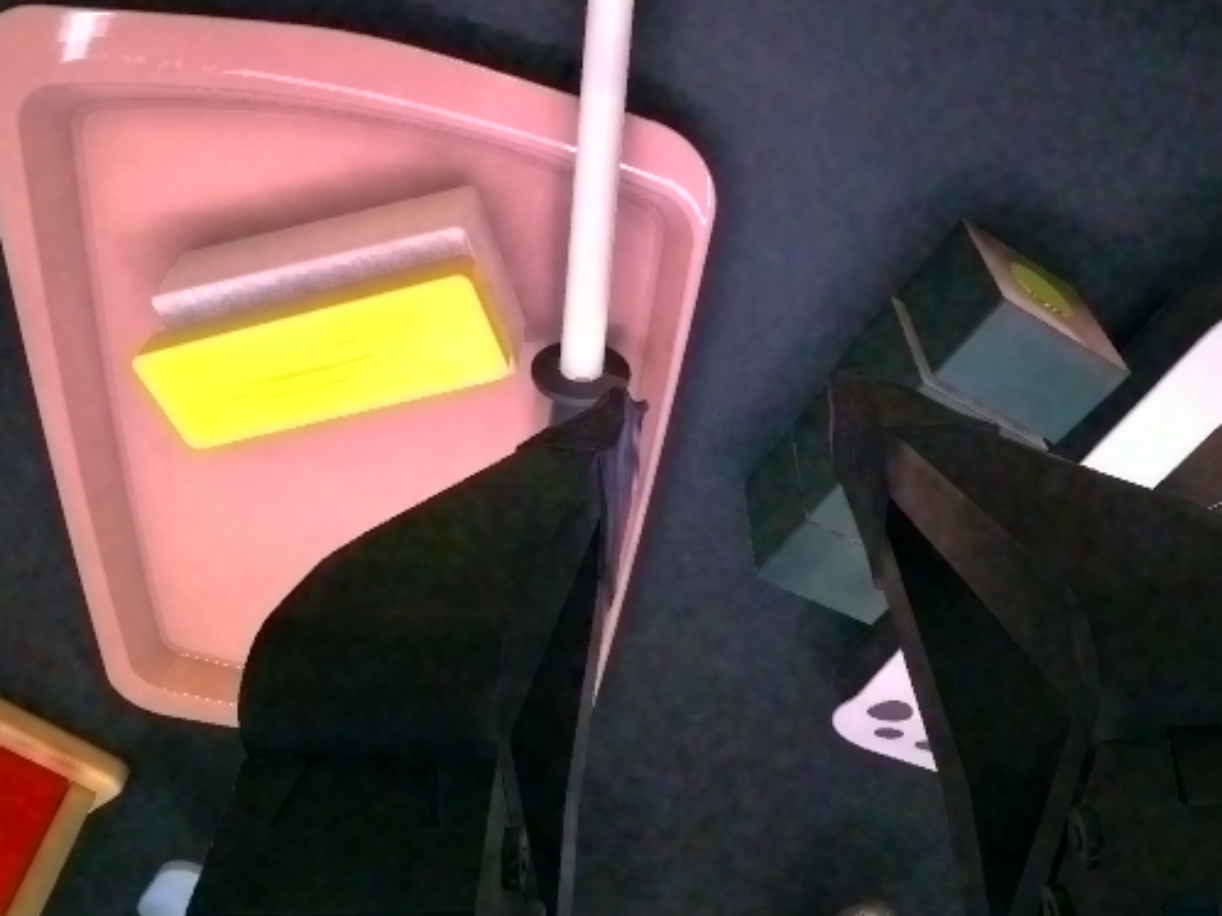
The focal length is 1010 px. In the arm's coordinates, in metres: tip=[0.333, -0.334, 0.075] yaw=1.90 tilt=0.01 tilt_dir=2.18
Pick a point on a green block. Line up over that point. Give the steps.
Green block: pixel (1005, 351)
Going straight down, the gripper lands at: (708, 184)
Error right in the image ≈ 0.059 m
Error up in the image ≈ -0.028 m
Image right, in the arm's axes = (cos(yaw), sin(yaw)) = (cos(1.90), sin(1.90)) = (-0.323, 0.946)
Image up, in the arm's axes = (-sin(yaw), cos(yaw)) = (-0.946, -0.323)
Move = error right · image right + error up · image up = 0.059 · (-0.323, 0.946) + (-0.028) · (-0.946, -0.323) = (0.007, 0.065) m
Target = tip + move = (0.333, -0.334) + (0.007, 0.065) = (0.340, -0.269) m
Length of the move = √(0.007² + 0.065²) = 0.065 m
Lined up before the move (within 0.02 m)? 0.065 ≥ 0.02, so no
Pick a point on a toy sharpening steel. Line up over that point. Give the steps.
Toy sharpening steel: pixel (581, 366)
Going straight down, the gripper lands at: (708, 184)
Error right in the image ≈ -0.030 m
Error up in the image ≈ -0.038 m
Image right, in the arm's axes = (cos(yaw), sin(yaw)) = (cos(1.90), sin(1.90)) = (-0.323, 0.946)
Image up, in the arm's axes = (-sin(yaw), cos(yaw)) = (-0.946, -0.323)
Move = error right · image right + error up · image up = -0.030 · (-0.323, 0.946) + (-0.038) · (-0.946, -0.323) = (0.046, -0.016) m
Target = tip + move = (0.333, -0.334) + (0.046, -0.016) = (0.379, -0.350) m
Length of the move = √(0.046² + (-0.016)²) = 0.049 m
Lined up before the move (within 0.02 m)? 0.049 ≥ 0.02, so no
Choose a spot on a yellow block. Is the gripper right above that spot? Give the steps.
Yellow block: pixel (314, 380)
Going straight down, the gripper lands at: (708, 184)
Error right in the image ≈ -0.084 m
Error up in the image ≈ -0.029 m
Image right, in the arm's axes = (cos(yaw), sin(yaw)) = (cos(1.90), sin(1.90)) = (-0.323, 0.946)
Image up, in the arm's axes = (-sin(yaw), cos(yaw)) = (-0.946, -0.323)
Move = error right · image right + error up · image up = -0.084 · (-0.323, 0.946) + (-0.029) · (-0.946, -0.323) = (0.055, -0.070) m
Target = tip + move = (0.333, -0.334) + (0.055, -0.070) = (0.388, -0.404) m
Length of the move = √(0.055² + (-0.070)²) = 0.089 m
Lined up (within 0.02 m)? 0.089 ≥ 0.02, so no
